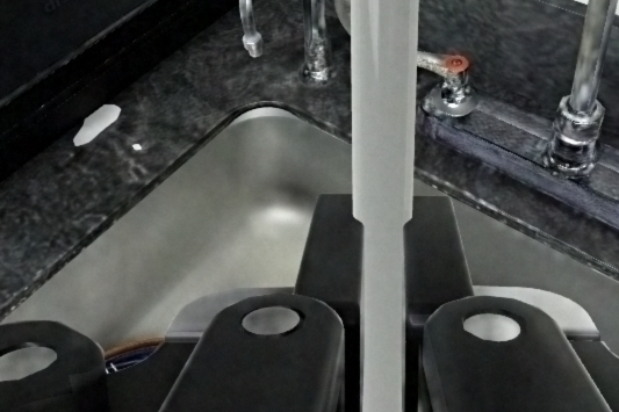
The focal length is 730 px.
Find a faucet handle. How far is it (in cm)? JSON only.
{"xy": [448, 64], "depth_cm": 55.5}
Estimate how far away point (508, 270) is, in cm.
57.8
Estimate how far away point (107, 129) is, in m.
0.619
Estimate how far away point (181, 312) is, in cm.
7.4
